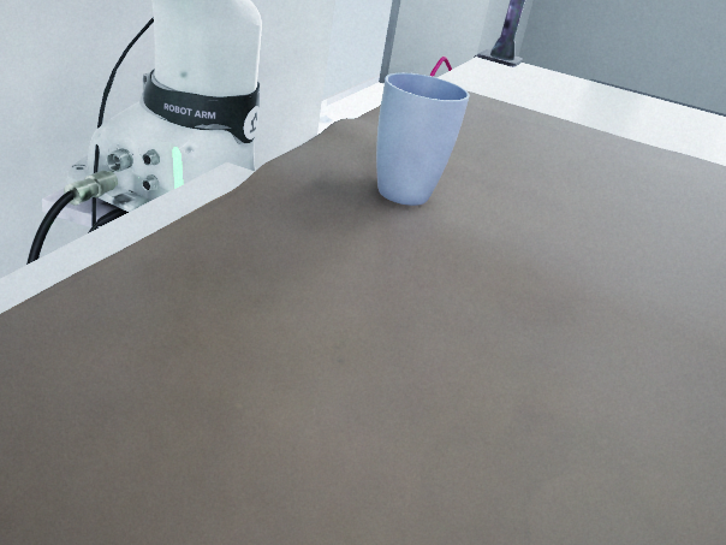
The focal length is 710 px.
What is the depth value of the point at [358, 471]?
Answer:
393 millimeters
Distance of the point at [51, 354] from the lens?
Answer:
435 millimeters
How far away from the viewer does the blue cup located at [426, 144] sit?
Answer:
634 millimeters
What is the distance between the point at [397, 355] and the blue cup located at [426, 144], measured point to point?
Answer:
225 millimeters
